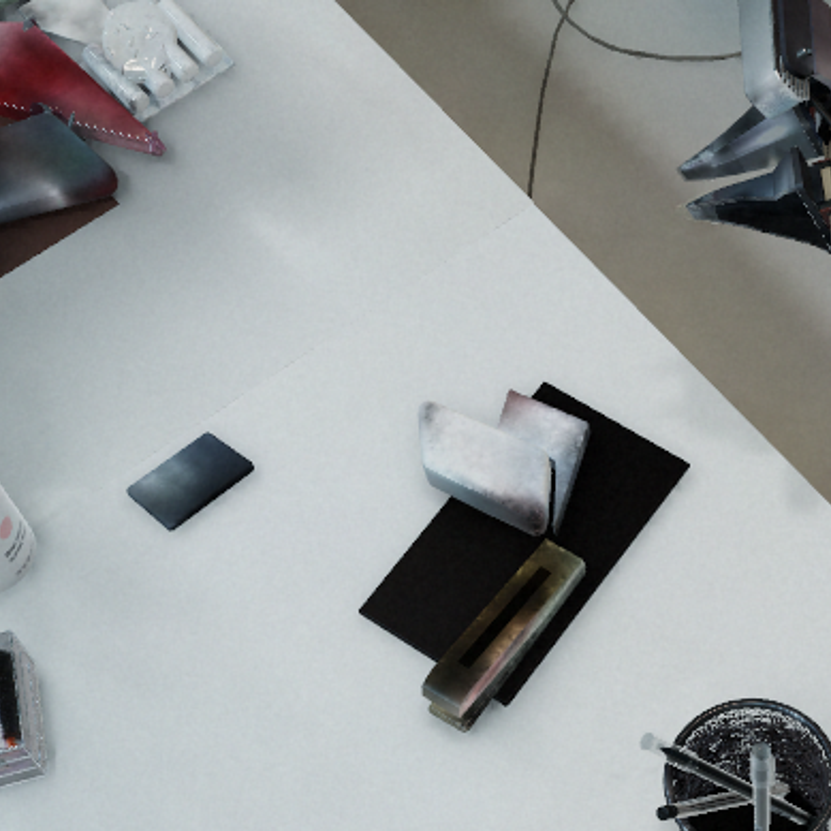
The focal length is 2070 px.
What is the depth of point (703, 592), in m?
1.211
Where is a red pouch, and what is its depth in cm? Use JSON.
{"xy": [35, 71], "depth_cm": 140.6}
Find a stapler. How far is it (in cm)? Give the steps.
Location: (535, 599)
Edges: (437, 717), (563, 549)
Size in the image = √((563 - 437)² + (717 - 549)²) = 210 px
True size ≈ 12.3 cm
Distance from the camera = focal length · true size / size in the image = 2070 · 12.3 / 210 = 121.2 cm
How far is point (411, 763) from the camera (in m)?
1.173
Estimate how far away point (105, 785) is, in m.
1.178
